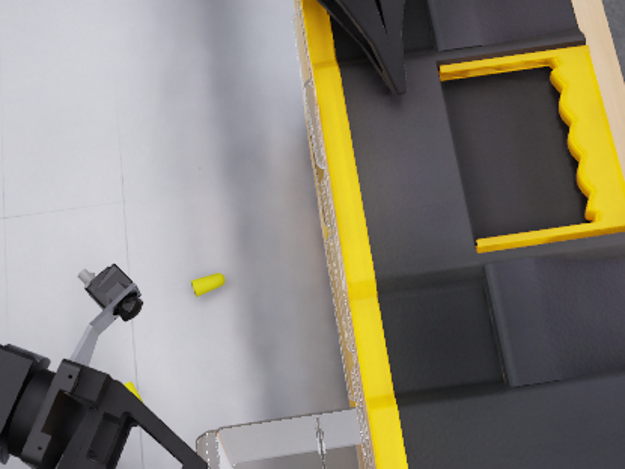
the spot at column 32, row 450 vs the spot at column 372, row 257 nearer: The spot at column 372, row 257.
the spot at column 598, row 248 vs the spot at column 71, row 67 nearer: The spot at column 598, row 248.
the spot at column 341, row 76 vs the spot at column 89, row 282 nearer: The spot at column 341, row 76.
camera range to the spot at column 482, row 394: 67.5 cm.
